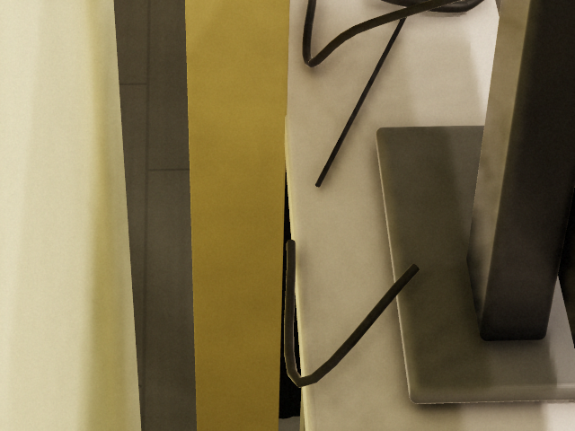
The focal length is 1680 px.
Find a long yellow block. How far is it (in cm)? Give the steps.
Location: (223, 269)
Opposite edges: (191, 215), (283, 215)
Size in pixels = 283 - 191 = 92 px
Physical size ~ 5.7 cm
Depth = focal length * physical size / size in pixels = 1680 * 5.7 / 92 = 104.1 cm
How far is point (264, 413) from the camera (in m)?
1.18
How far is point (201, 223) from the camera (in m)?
1.05
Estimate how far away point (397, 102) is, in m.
1.00
